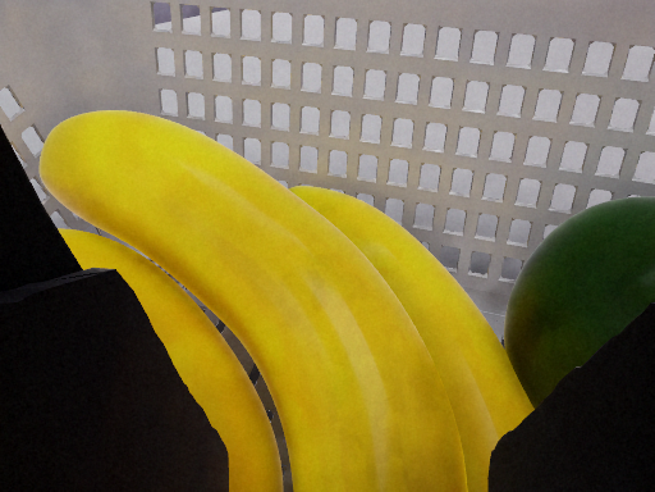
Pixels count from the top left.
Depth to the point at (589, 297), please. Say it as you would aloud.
one hundred thirty-six millimetres

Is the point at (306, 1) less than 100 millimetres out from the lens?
no

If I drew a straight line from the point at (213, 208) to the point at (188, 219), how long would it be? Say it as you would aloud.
seven millimetres

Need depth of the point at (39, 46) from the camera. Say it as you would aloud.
one hundred ninety-seven millimetres

